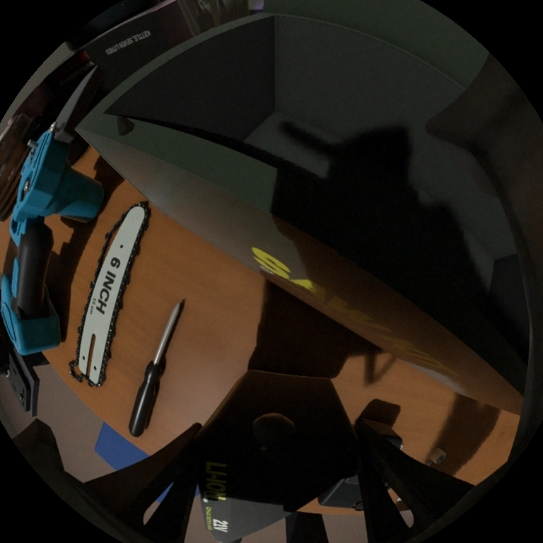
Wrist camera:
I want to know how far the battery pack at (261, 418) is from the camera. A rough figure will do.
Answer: 0.07 metres
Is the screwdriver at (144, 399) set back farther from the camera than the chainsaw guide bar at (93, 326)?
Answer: no
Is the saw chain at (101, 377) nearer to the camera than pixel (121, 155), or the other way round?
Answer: pixel (121, 155)
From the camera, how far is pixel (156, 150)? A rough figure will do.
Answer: 0.05 metres
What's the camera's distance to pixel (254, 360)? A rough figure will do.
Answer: 0.15 metres
